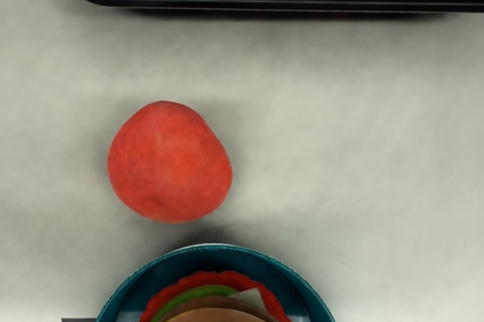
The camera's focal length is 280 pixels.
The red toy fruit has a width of 47 mm.
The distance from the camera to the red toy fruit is 99 mm.
